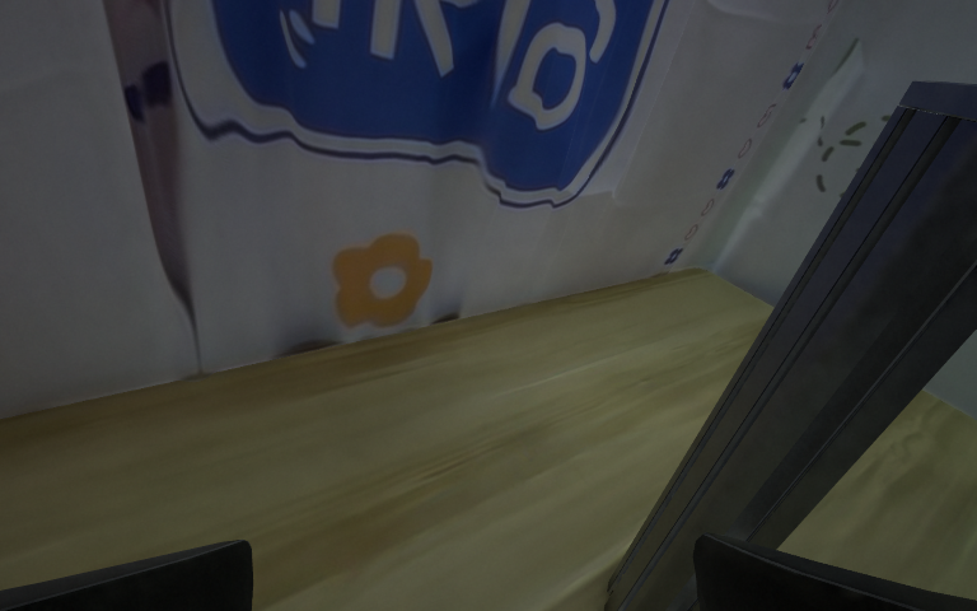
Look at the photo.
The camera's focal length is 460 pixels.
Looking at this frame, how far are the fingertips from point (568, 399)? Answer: roughly 39.0 cm
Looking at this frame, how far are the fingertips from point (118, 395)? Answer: roughly 40.7 cm
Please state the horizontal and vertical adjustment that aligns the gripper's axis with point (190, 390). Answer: left: 24.4 cm, then down: 4.0 cm
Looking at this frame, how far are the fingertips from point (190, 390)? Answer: roughly 38.9 cm
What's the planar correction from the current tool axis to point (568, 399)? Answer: right: 8.1 cm, then down: 6.7 cm
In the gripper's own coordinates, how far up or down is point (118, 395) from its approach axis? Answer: down: 4.0 cm
